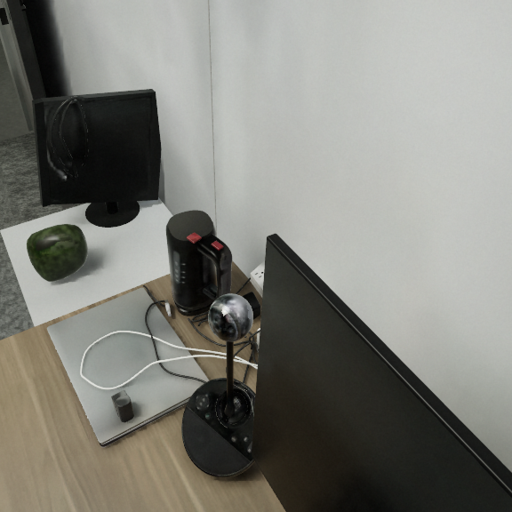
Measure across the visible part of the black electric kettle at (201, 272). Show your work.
Physical size ~ 22.1 cm
Endpoints: (195, 209), (205, 311)
Size in the image = sqrt((205 - 195)**2 + (311 - 209)**2) = 102 px
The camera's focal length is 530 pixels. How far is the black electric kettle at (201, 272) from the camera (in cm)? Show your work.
Distance from the camera = focal length * physical size / size in the image = 530 * 22.1 / 102 = 114.8 cm
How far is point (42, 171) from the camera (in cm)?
150.5
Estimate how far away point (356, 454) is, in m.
0.497
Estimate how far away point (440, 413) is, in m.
0.374
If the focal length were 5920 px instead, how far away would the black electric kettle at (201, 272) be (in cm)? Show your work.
Distance from the camera = focal length * physical size / size in the image = 5920 * 22.1 / 102 = 1282.7 cm
